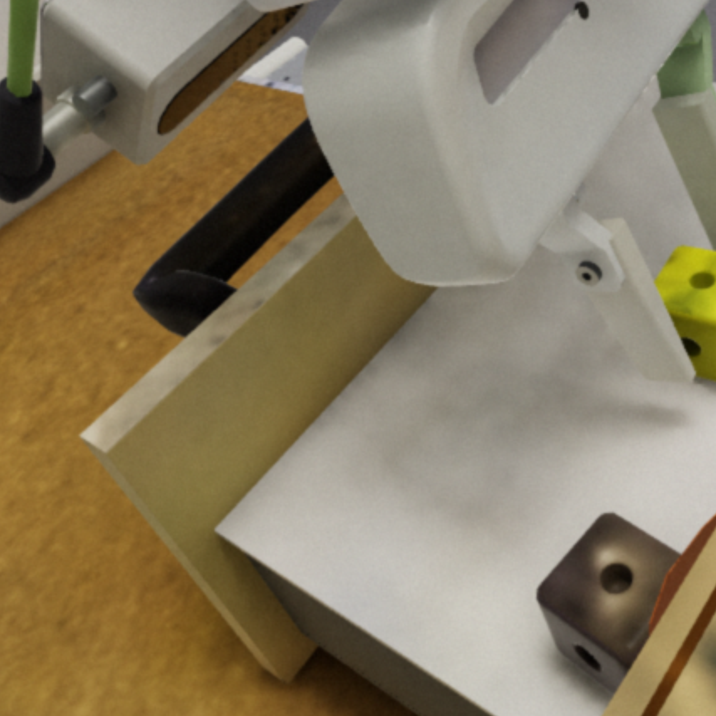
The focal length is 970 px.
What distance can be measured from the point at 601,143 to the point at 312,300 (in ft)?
0.481

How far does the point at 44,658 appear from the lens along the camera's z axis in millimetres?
499

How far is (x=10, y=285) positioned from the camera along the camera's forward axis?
29.83 inches

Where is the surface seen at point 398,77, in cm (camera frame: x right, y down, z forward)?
(0.9, -6.4, 21.7)

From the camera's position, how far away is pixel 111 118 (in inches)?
12.08

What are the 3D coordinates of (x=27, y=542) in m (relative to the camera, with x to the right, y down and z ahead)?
(-0.175, 0.097, 0.558)

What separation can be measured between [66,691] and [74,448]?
159mm

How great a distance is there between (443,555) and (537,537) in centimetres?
3.3

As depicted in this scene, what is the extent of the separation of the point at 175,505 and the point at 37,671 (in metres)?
0.181

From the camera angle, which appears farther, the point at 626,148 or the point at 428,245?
the point at 626,148

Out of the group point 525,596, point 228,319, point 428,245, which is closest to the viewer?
point 428,245

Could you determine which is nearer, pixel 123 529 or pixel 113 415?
pixel 113 415

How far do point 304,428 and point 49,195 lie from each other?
53.3cm

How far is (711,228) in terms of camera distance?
1.182 feet

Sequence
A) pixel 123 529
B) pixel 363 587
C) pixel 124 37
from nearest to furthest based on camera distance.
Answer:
pixel 124 37 → pixel 363 587 → pixel 123 529

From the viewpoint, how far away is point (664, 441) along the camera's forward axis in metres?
0.338

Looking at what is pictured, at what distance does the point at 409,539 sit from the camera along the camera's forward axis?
348 mm

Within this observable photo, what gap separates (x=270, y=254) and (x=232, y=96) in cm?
26.5

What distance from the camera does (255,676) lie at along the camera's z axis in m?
0.453

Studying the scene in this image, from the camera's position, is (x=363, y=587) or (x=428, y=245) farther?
(x=363, y=587)

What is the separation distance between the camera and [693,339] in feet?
1.098

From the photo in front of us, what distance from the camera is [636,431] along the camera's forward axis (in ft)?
1.131

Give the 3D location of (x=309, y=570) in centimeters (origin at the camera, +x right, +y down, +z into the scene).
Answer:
(-1.6, 7.3, 35.4)
